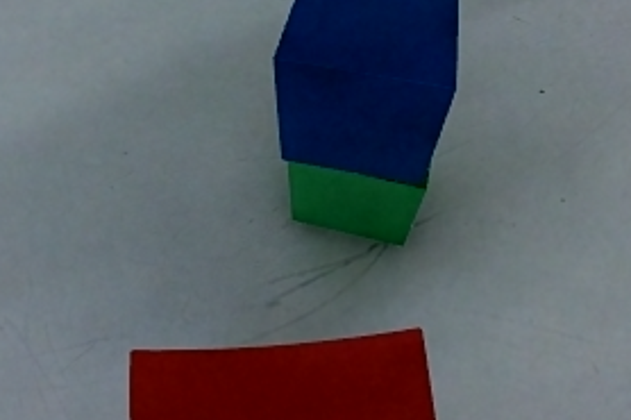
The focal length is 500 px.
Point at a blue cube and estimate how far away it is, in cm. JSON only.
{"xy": [339, 42], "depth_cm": 13.6}
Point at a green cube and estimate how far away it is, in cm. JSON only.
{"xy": [393, 207], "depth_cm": 18.4}
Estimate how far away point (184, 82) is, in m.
0.262
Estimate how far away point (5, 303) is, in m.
0.195
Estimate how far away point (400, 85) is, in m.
0.130
